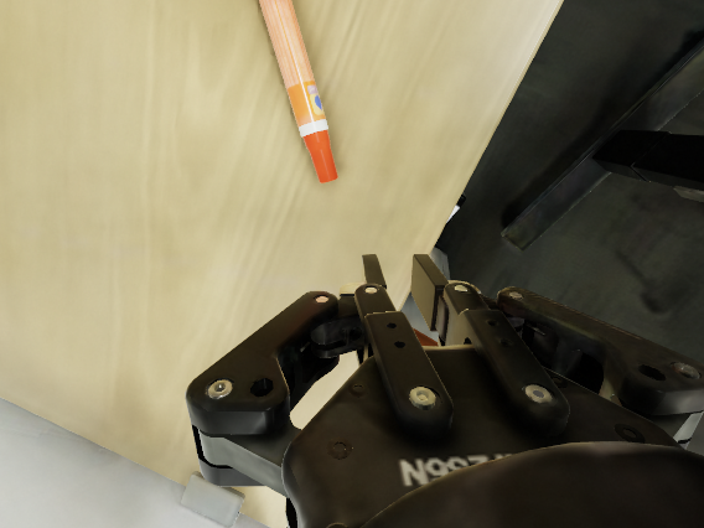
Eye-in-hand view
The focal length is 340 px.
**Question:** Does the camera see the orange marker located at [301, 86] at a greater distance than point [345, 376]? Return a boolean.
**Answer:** False

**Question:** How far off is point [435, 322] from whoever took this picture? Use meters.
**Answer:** 0.143 meters, roughly.

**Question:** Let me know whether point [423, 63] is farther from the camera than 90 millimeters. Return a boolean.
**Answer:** True

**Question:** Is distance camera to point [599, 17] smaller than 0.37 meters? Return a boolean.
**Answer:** False

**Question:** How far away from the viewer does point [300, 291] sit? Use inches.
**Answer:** Approximately 9.6 inches.

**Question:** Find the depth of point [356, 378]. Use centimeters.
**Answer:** Its depth is about 8.9 centimeters.

